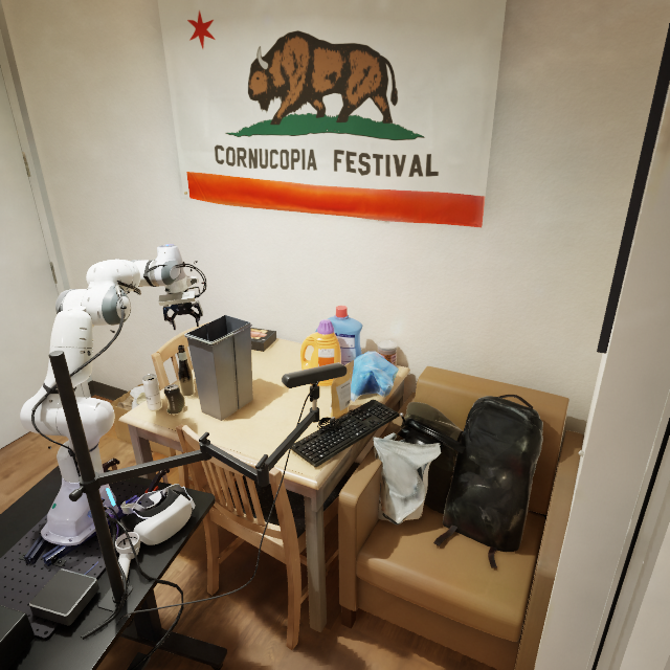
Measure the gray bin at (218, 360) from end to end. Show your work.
Real size ≈ 38.0 cm
Opposite edges: (215, 319), (236, 411)
Size in pixels = √((236 - 215)² + (411 - 319)²) = 94 px
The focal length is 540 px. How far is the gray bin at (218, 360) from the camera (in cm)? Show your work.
Distance = focal length · real size / size in pixels = 540 · 38.0 / 94 = 218.3 cm
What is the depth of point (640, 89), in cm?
170.9
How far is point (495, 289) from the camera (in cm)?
218.0
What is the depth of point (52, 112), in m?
2.918
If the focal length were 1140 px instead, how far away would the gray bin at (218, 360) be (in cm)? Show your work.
Distance = focal length · real size / size in pixels = 1140 · 38.0 / 94 = 460.9 cm
